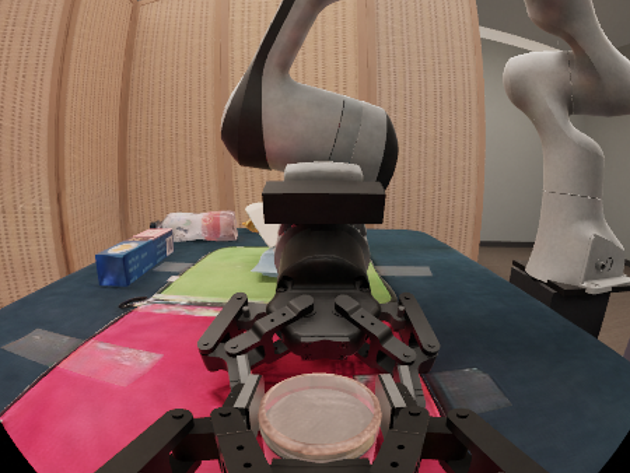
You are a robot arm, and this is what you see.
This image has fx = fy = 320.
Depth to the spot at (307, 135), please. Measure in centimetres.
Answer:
Maybe 28.1 centimetres.
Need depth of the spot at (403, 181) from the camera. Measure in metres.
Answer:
Close to 1.129 metres.
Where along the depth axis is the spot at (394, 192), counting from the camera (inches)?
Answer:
Approximately 44.6 inches.
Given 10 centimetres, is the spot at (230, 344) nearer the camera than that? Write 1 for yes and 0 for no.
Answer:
0
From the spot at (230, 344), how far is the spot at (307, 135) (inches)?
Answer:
It comes to 7.5 inches.
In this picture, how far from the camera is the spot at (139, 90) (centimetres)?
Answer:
Maybe 114.0 centimetres.
